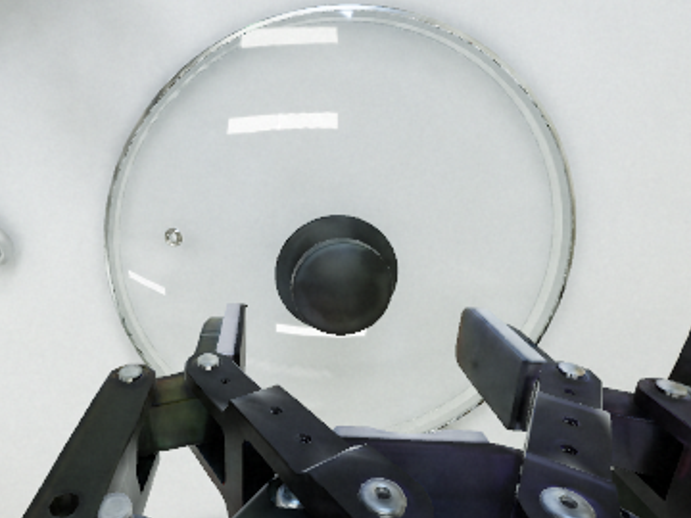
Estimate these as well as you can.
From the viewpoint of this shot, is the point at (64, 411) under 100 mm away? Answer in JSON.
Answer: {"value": false}
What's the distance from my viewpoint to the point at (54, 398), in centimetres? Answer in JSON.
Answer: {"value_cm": 26.1}
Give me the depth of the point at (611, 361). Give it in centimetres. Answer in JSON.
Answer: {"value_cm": 31.4}
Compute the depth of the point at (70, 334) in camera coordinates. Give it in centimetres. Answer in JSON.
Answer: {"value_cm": 25.0}
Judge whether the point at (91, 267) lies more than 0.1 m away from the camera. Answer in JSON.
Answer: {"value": true}
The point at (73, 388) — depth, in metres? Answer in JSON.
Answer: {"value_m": 0.261}
